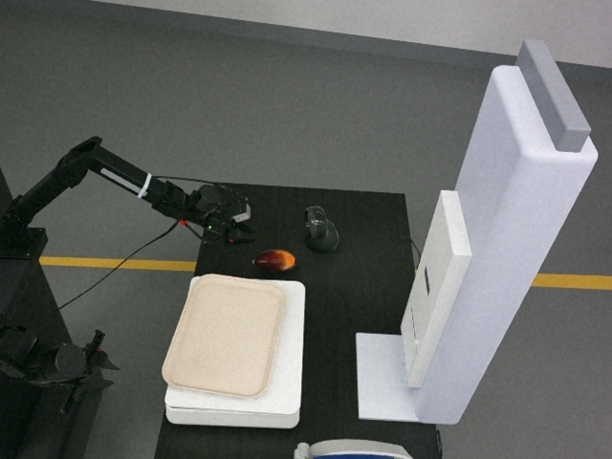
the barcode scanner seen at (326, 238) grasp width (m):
0.1
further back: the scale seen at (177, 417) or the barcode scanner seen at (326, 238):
barcode scanner
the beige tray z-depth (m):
1.5
